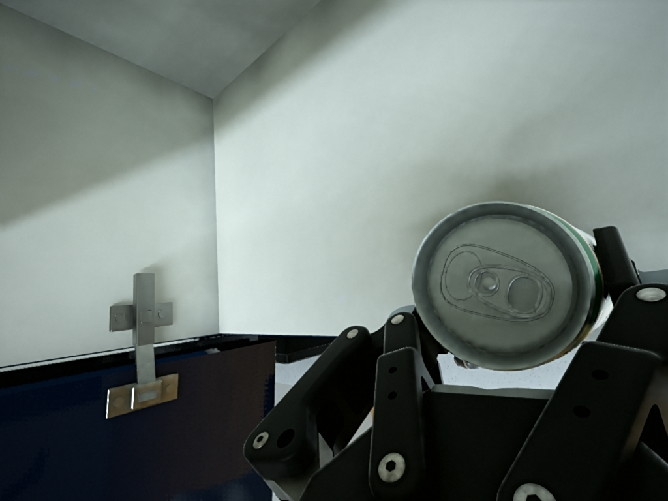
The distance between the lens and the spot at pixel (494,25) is 19.8 centimetres.
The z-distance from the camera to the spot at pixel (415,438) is 6.6 centimetres.
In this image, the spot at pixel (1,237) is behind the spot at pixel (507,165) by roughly 7.0 centimetres.
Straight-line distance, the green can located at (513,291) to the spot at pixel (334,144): 22.3 centimetres.
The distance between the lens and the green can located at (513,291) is 9.3 centimetres.
